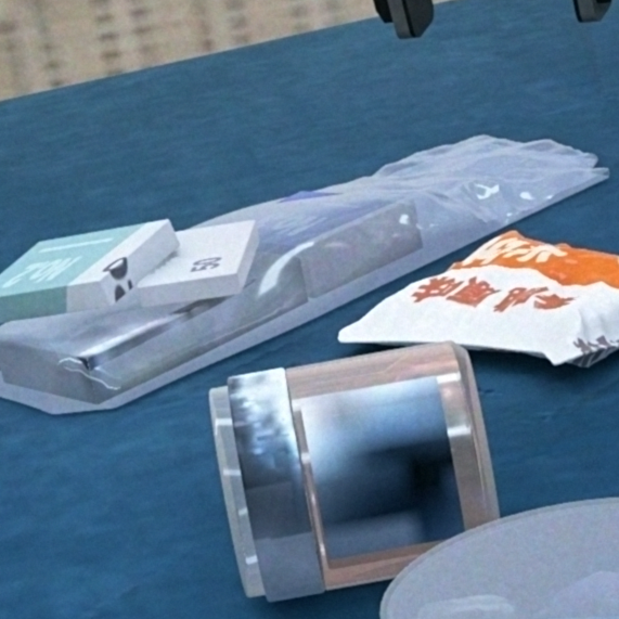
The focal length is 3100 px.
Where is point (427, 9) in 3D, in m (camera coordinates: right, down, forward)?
(0.041, -0.103, 1.066)

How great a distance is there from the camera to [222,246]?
1212mm

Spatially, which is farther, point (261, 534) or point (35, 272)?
point (35, 272)

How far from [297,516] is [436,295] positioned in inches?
9.33

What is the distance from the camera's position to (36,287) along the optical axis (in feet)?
3.939

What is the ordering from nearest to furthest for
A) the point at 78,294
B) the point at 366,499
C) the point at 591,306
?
the point at 366,499 → the point at 591,306 → the point at 78,294

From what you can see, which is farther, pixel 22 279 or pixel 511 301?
pixel 22 279

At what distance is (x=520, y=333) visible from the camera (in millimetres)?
1114

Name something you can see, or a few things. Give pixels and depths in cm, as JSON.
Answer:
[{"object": "clear plastic bag", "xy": [106, 344], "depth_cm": 117.0}]

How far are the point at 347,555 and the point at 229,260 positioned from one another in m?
0.280

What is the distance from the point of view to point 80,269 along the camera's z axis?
119.9 cm

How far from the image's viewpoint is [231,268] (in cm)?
118.7

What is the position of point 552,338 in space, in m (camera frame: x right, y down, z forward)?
(0.086, 0.010, 1.101)

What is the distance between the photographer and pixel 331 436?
3.044 ft

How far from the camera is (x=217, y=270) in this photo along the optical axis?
3.896 ft

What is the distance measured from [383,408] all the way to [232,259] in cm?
27.5

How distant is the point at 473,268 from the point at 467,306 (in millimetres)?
29

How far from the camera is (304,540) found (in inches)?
36.60
